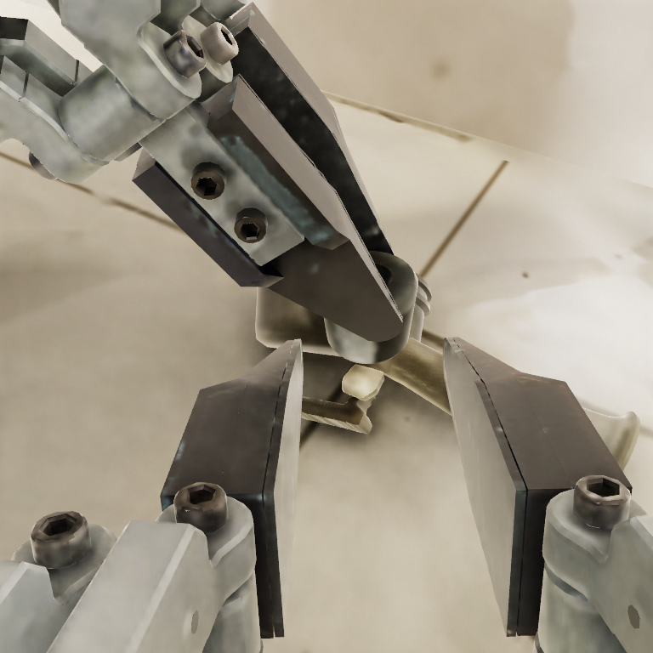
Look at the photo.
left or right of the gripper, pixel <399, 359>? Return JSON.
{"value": "right"}

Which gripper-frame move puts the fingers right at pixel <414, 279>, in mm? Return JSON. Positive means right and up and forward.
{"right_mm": 9, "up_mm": 9, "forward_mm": 17}

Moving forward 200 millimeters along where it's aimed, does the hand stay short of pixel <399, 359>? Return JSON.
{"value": false}

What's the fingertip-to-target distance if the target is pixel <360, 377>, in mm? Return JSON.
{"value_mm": 108}

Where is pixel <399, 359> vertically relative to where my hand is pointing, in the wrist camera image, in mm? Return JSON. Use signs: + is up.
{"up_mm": -50}

